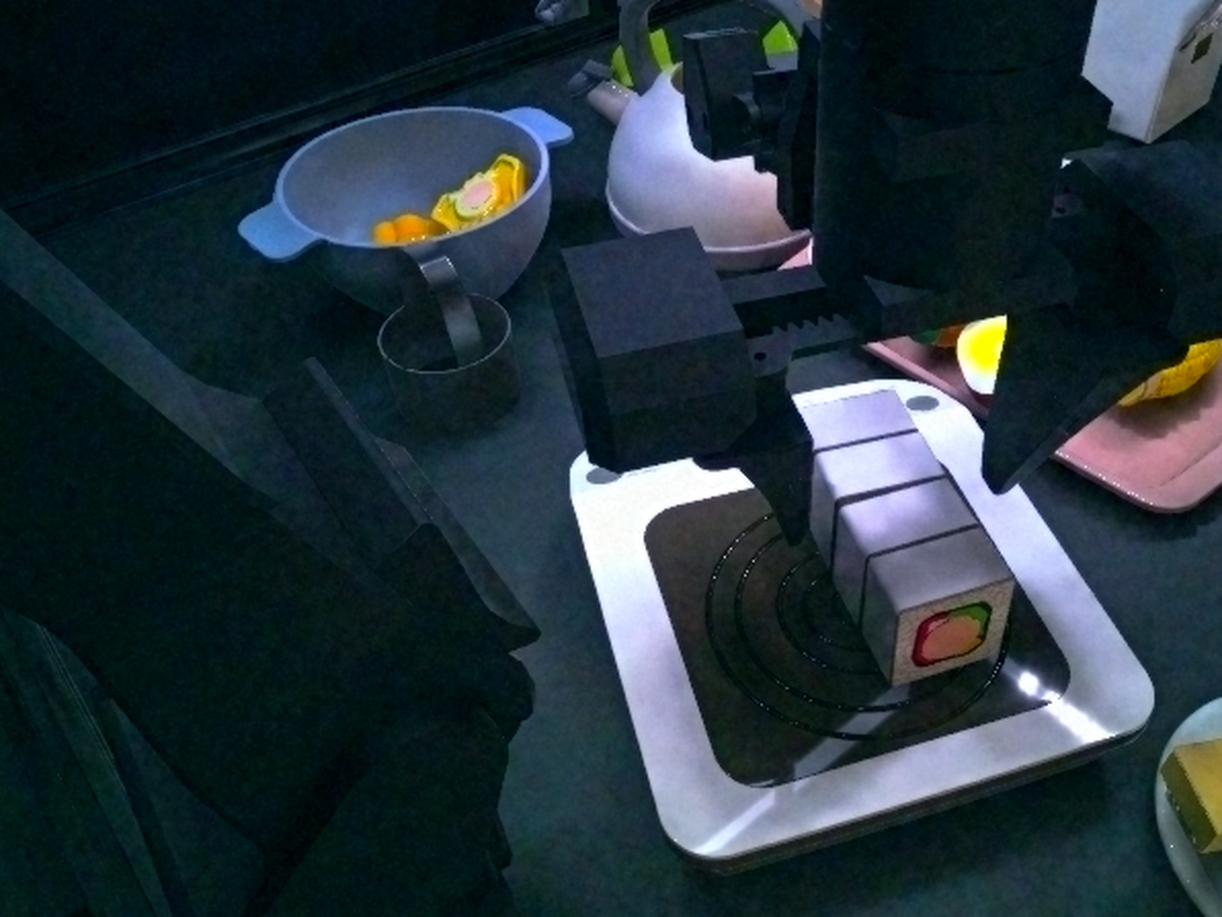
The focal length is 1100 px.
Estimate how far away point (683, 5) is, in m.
0.749
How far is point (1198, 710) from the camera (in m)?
0.354
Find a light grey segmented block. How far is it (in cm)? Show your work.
Position in the image: (862, 468)
Edges: (809, 525), (920, 432)
Apparent span = √((920 − 809)² + (525 − 432)²) = 145 px
Actual span ≈ 4.8 cm
Distance from the camera = focal length × actual span / apparent span = 1100 × 4.8 / 145 = 36.4 cm
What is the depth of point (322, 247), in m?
0.465
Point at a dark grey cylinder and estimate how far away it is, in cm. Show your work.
Position in the image: (417, 335)
Edges: (413, 242), (476, 430)
Apparent span = √((476 − 413)² + (430 − 242)²) = 198 px
Actual span ≈ 8.0 cm
Distance from the camera = focal length × actual span / apparent span = 1100 × 8.0 / 198 = 44.4 cm
